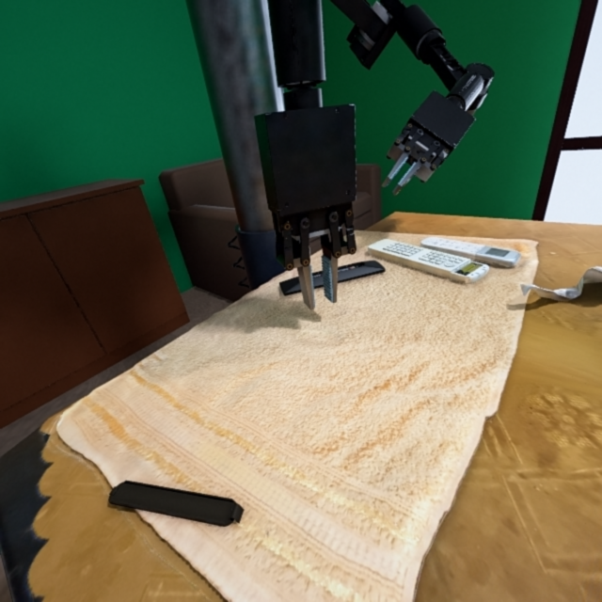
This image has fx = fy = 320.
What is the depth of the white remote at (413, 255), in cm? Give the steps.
True size: about 21.1 cm
Edges: (371, 243), (484, 276)
Size in pixels = sqrt((484 - 371)^2 + (276 - 243)^2) = 118 px
Depth = focal length * true size / size in pixels = 320 * 21.1 / 118 = 57.2 cm
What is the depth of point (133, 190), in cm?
159.8
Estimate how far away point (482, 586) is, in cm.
18.5
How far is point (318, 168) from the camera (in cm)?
32.3
